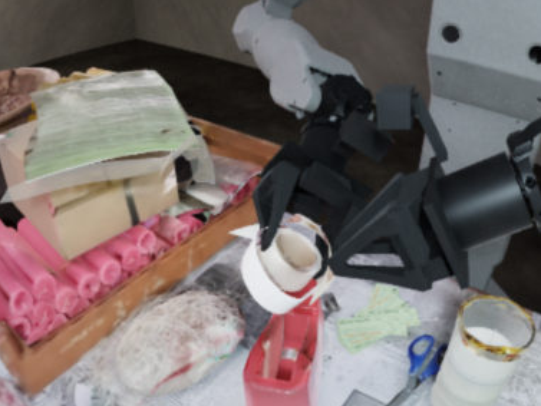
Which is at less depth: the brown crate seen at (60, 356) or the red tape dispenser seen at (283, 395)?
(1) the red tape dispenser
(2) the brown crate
1
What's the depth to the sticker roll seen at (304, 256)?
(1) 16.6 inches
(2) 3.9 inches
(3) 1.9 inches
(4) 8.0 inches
1
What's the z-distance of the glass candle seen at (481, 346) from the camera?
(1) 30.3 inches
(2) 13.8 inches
2
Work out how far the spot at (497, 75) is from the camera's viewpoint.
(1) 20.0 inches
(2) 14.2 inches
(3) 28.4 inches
1
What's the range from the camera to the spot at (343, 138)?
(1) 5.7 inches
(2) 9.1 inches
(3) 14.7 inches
3
